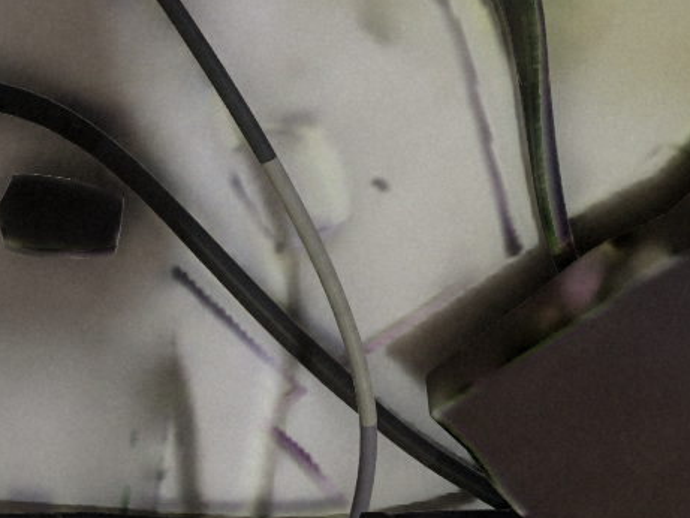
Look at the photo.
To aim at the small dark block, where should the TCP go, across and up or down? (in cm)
2.2 to the left / 1.4 up
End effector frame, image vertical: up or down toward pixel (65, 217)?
up
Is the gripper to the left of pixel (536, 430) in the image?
Yes.
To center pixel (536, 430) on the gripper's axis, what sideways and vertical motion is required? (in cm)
5.1 to the right / 1.6 down
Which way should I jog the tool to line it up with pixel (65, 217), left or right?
left
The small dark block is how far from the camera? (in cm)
15.5
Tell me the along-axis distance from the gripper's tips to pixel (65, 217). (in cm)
5.5
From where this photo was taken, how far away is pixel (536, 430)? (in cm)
15.5
